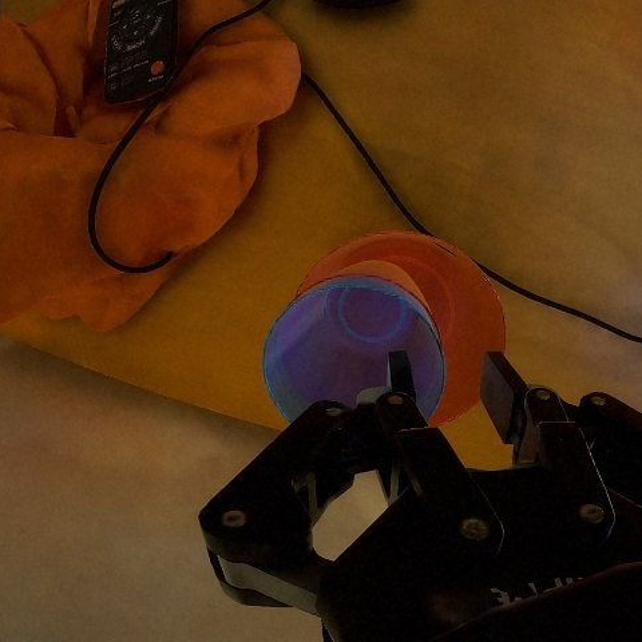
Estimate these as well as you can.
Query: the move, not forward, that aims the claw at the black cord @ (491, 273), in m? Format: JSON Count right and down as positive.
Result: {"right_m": 0.039, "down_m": -0.027}
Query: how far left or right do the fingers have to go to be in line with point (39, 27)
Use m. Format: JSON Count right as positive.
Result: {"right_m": -0.249}
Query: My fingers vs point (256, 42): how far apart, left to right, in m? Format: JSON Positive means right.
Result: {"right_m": -0.093}
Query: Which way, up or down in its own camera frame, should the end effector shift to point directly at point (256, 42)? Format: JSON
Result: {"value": "up"}
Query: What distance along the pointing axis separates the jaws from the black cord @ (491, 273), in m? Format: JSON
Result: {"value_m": 0.068}
